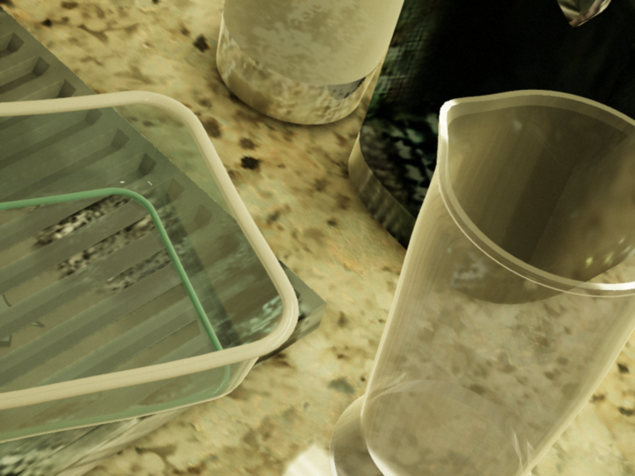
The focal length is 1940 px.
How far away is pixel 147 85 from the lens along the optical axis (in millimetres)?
976

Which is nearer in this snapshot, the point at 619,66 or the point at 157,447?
the point at 157,447

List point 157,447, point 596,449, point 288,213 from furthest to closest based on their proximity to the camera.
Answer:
point 288,213 → point 596,449 → point 157,447

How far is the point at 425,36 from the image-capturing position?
0.940 meters

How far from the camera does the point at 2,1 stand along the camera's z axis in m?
0.994

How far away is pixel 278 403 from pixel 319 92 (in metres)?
0.181

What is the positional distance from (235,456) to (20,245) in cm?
13.5

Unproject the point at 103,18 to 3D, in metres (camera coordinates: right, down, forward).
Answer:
(-0.111, -0.113, 1.003)

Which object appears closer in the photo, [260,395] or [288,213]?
[260,395]

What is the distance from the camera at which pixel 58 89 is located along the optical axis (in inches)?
36.79

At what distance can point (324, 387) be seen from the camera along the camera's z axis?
2.842 ft

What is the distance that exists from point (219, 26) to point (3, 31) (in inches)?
4.92

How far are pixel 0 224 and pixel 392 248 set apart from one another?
0.192m

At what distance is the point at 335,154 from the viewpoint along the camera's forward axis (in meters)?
0.974

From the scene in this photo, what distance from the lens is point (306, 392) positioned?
33.93 inches

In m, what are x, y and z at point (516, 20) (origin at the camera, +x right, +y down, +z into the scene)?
(0.096, -0.105, 0.935)

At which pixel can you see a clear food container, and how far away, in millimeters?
(200,237), 862 millimeters

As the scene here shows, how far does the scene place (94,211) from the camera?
881 millimetres
